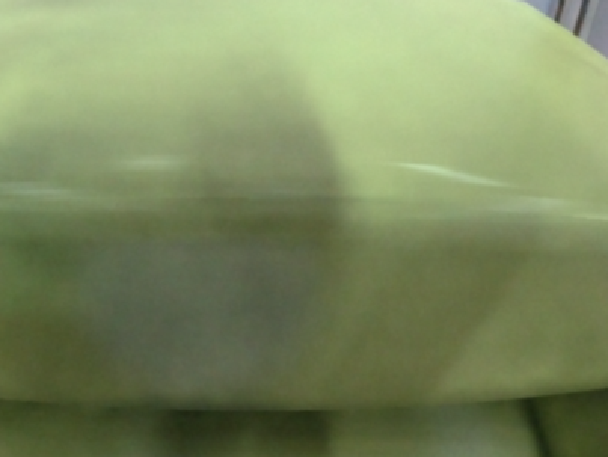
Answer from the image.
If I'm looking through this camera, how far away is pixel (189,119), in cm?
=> Approximately 6.7 centimetres
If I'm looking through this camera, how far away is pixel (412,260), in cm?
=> Approximately 6.6 centimetres
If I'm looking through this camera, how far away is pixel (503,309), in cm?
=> Approximately 7.6 centimetres
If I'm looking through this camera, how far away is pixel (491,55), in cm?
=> Approximately 11.1 centimetres
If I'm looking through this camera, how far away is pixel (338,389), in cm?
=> Approximately 8.6 centimetres
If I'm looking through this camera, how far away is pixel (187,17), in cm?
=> Approximately 10.4 centimetres
